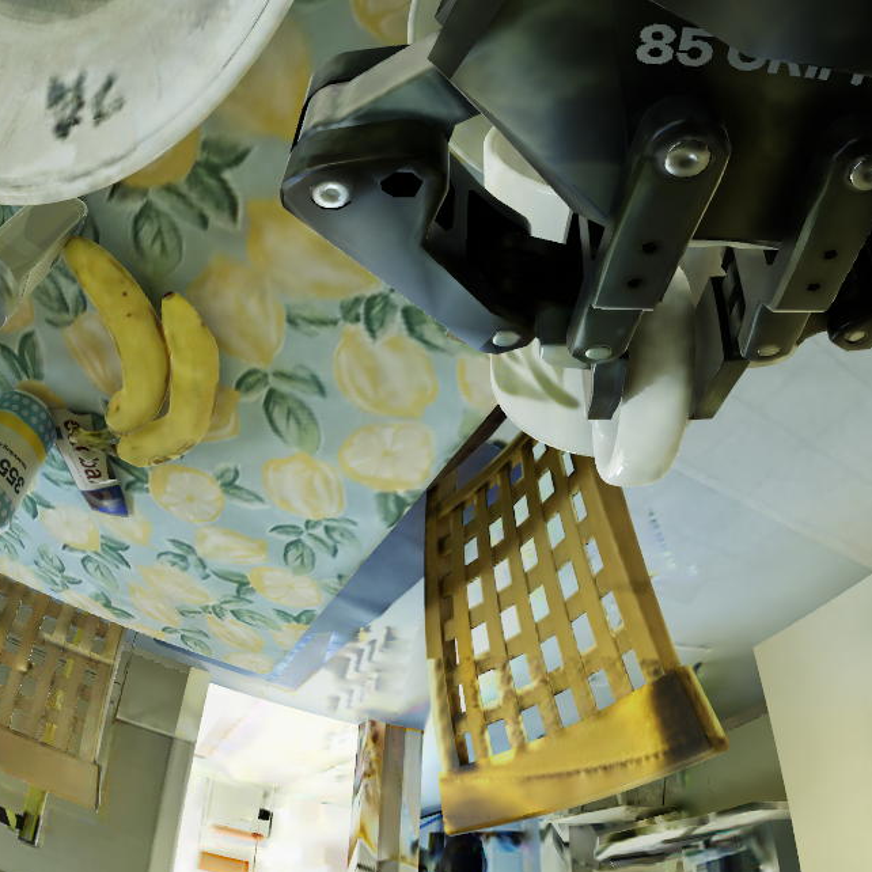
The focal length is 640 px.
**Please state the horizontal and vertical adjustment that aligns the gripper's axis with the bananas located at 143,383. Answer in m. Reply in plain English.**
Shift 0.285 m left and 0.098 m up.

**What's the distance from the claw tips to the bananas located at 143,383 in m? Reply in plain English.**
Around 0.353 m, I'd say.

